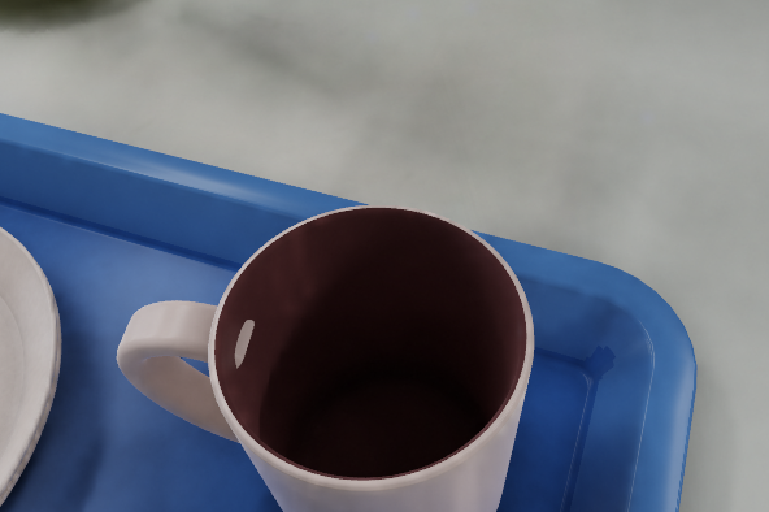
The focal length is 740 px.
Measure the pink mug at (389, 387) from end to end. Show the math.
True span: about 9.4 cm
Endpoints: (249, 257), (502, 492)
Span in pixels = sqrt((502 - 249)^2 + (492 - 257)^2) = 345 px
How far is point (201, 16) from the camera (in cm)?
42.0
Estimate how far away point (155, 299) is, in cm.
30.4
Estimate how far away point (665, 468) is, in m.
0.224
